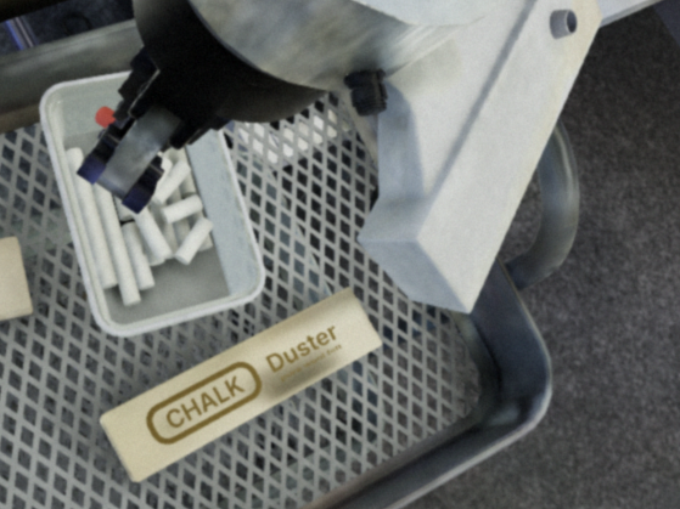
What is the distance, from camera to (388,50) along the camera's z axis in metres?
0.203

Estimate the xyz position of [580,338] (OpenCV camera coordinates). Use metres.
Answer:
(0.372, 0.130, 1.283)

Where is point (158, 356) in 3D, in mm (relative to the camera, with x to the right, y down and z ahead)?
(-99, 56, 449)

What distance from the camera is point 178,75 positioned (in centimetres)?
25.3

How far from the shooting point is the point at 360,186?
4.071ft

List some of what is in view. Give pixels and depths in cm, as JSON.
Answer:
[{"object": "board rubber", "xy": [256, 383], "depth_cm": 43.0}, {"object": "trolley", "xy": [4, 92], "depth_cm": 43.8}]

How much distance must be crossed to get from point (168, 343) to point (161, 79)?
0.728 ft

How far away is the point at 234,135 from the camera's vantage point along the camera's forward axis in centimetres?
49.7

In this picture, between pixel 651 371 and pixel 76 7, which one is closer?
pixel 76 7

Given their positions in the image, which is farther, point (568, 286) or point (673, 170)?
point (673, 170)

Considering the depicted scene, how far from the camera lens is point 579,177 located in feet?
4.473

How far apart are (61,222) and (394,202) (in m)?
0.270

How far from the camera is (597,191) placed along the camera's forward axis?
53.82 inches

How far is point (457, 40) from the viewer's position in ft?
0.829

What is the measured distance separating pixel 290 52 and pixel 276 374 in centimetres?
25.5

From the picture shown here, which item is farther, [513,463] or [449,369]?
[513,463]

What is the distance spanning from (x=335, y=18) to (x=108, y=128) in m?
0.158

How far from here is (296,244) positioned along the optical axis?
731mm
